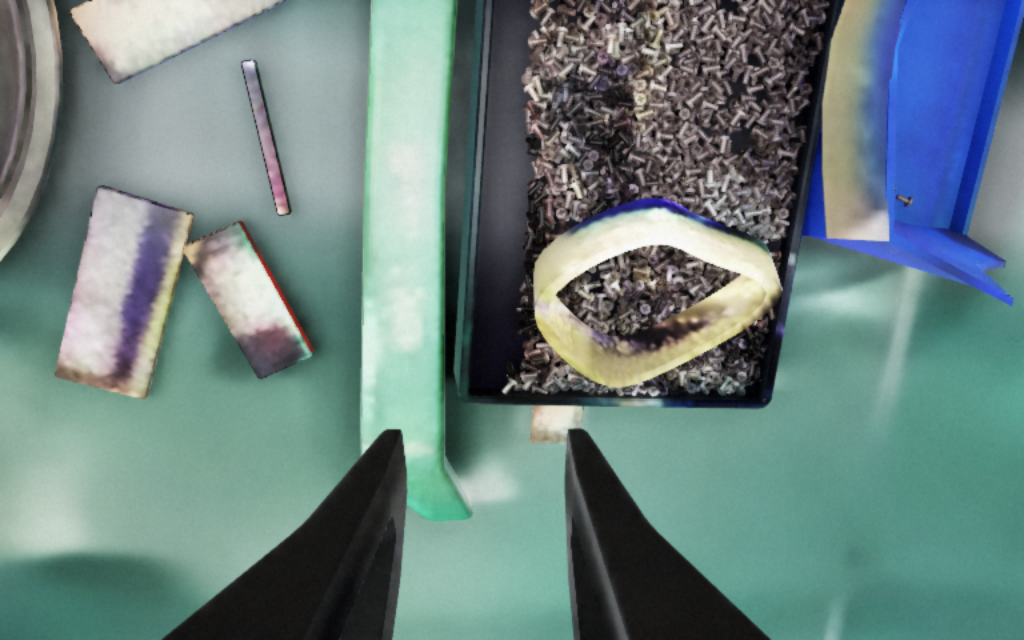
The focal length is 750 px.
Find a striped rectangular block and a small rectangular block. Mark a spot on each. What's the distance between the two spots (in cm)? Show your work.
Striped rectangular block: pixel (123, 228), depth ≈ 22.3 cm
Small rectangular block: pixel (219, 254), depth ≈ 22.6 cm
Offset in the image plane ≈ 2.8 cm
Depth offset = 22.6 − 22.3 = 0.3 cm
Straight-line distance = √(offset in the image plane² + depth offset²) = √(2.8² + 0.3²) = 2.8 cm
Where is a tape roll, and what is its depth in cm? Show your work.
Position in the image: (619, 368)
Edges: (544, 336), (749, 234)
Size in the image = √((749 − 544)² + (336 − 234)²) = 229 px
Actual size ≈ 7.2 cm
Depth = focal length × actual size ÷ size in the image = 750 × 7.2 ÷ 229 = 23.6 cm
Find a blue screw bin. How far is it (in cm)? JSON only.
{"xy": [908, 118], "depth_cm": 25.0}
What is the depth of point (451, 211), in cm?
24.0
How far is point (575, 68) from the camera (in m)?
0.215
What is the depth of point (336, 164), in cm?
23.0
